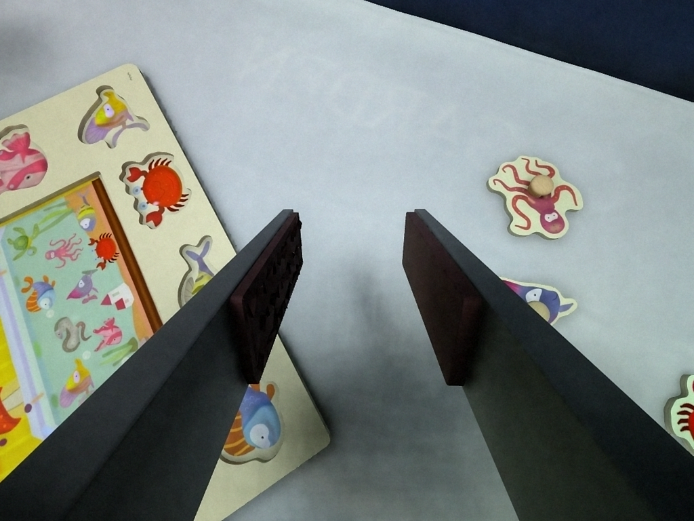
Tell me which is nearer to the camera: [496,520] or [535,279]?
[496,520]

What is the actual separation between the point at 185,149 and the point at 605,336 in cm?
29.4

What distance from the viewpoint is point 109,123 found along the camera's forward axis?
205mm

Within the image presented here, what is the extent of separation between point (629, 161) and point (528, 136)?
0.223 feet

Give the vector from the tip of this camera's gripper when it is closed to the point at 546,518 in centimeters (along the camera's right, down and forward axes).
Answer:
(1.9, 3.5, -6.8)

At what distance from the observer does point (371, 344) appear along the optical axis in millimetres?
166

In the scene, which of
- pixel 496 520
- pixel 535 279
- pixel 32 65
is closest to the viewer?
pixel 496 520

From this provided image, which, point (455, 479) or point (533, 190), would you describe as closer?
point (455, 479)

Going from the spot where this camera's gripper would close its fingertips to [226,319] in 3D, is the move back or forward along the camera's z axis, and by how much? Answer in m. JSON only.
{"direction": "back", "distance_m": 0.054}

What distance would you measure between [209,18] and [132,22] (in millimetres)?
64

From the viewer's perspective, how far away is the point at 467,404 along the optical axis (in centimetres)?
15.7

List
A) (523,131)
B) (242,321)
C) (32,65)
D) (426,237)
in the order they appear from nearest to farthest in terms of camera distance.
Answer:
(242,321)
(426,237)
(523,131)
(32,65)

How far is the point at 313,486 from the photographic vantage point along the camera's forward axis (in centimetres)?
14.9

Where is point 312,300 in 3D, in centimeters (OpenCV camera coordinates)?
(-2.1, 2.5, 17.4)

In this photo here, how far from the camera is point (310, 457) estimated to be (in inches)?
5.74

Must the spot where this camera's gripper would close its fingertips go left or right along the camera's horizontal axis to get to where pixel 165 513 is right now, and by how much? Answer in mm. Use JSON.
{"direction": "left", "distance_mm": 21}

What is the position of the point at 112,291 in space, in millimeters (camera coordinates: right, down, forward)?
(-144, 19, 175)

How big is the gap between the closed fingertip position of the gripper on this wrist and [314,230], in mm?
91

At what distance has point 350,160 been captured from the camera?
198mm

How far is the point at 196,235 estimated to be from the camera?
18.0cm

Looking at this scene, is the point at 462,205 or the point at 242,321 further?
the point at 462,205

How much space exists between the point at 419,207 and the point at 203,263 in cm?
14.2

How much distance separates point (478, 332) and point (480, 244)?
0.150 m

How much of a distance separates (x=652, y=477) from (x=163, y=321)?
0.196 m

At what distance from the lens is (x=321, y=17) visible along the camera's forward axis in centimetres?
23.4

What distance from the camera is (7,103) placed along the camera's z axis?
0.218 meters

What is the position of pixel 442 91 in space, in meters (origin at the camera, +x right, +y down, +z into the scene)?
(0.071, -0.126, 0.212)
